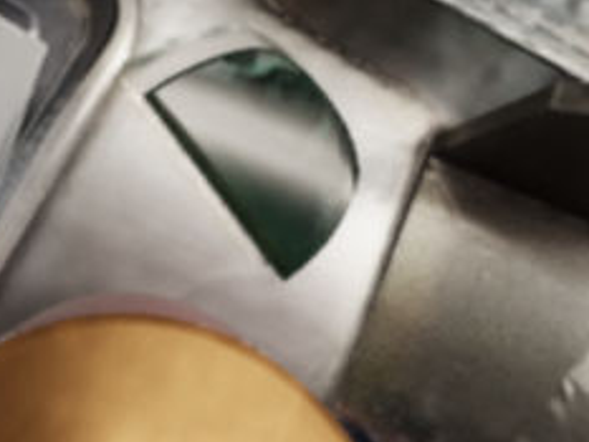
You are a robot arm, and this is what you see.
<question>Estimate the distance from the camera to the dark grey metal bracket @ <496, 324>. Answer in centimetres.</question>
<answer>29.9 cm</answer>
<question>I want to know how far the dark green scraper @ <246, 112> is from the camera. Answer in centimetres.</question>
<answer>28.4 cm</answer>
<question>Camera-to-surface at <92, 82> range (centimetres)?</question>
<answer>25.5 cm</answer>
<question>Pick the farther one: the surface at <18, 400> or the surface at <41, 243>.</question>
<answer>the surface at <41, 243></answer>
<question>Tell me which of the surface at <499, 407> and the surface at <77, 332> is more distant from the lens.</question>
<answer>the surface at <499, 407></answer>
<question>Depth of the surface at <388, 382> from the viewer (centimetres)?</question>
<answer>28.8 cm</answer>
